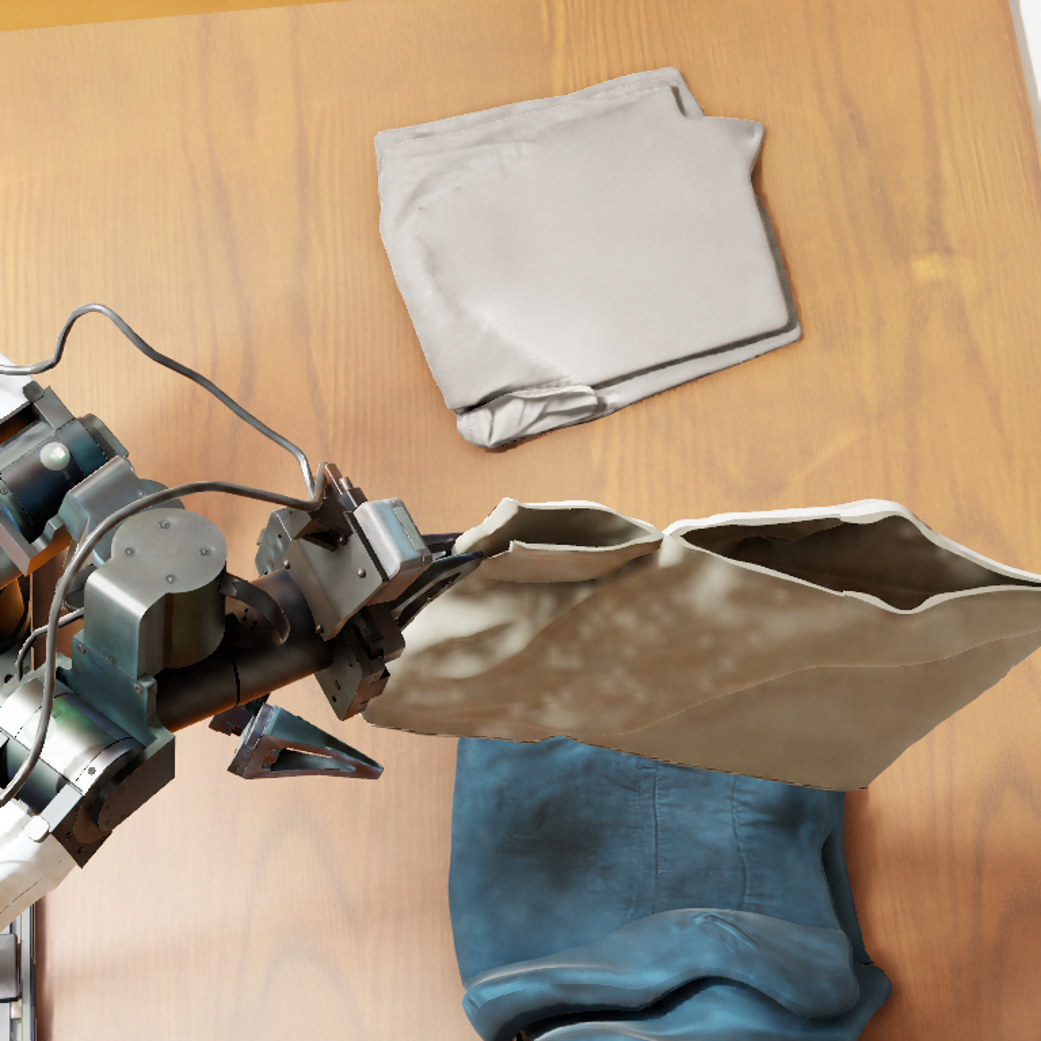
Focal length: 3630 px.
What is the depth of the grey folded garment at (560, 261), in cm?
260.4
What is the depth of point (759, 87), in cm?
268.5
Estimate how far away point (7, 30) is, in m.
2.733
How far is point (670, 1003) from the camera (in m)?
2.228
